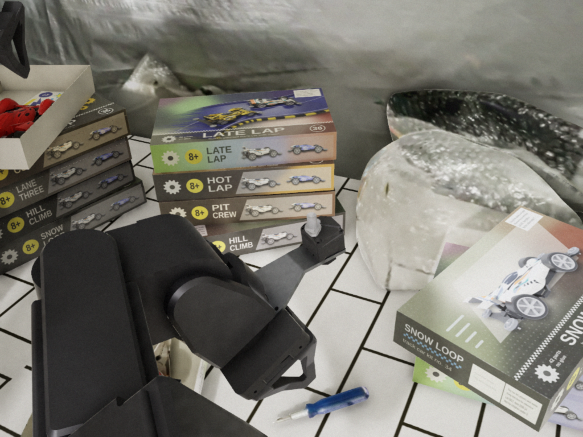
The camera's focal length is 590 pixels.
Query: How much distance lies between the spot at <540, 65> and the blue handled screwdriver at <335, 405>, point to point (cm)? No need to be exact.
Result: About 53 cm.
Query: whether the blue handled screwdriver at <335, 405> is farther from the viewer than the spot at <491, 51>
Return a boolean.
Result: False
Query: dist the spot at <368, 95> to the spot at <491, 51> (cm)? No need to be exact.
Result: About 18 cm.
